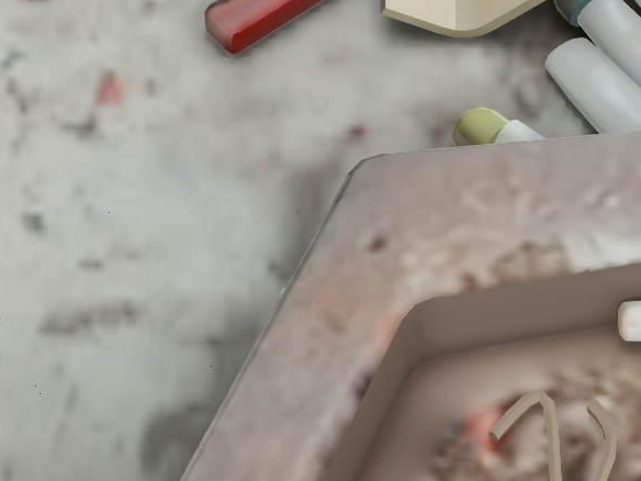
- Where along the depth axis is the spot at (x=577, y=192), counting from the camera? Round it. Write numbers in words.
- Fifty-three centimetres.
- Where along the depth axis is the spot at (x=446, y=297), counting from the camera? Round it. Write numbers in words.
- Fifty-two centimetres.
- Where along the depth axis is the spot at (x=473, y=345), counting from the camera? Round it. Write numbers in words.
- Fifty-three centimetres.
